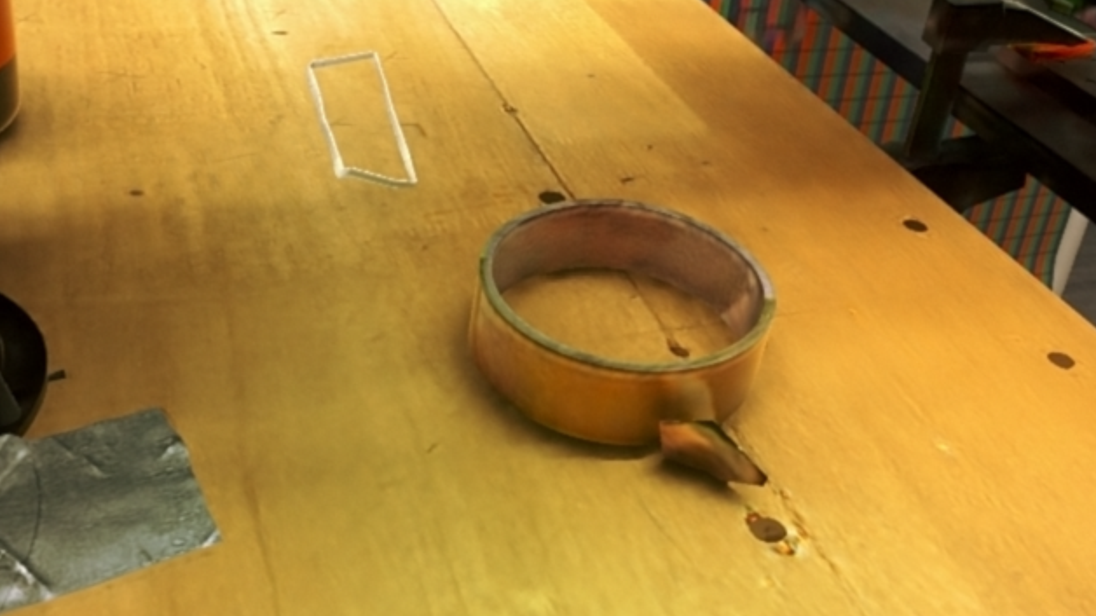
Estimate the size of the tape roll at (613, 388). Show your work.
Actual size: about 7.7 cm
Edge pixels: (476, 280), (758, 363)
Apparent size = sqrt((758 - 476)^2 + (363 - 280)^2) = 294 px
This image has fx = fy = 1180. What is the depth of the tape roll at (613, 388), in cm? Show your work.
Depth = focal length * actual size / apparent size = 1180 * 7.7 / 294 = 30.9 cm
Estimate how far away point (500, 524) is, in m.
0.27
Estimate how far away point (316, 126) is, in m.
0.43
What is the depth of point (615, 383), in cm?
28.8
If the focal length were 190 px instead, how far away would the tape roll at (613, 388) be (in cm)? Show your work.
Depth = focal length * actual size / apparent size = 190 * 7.7 / 294 = 5.0 cm
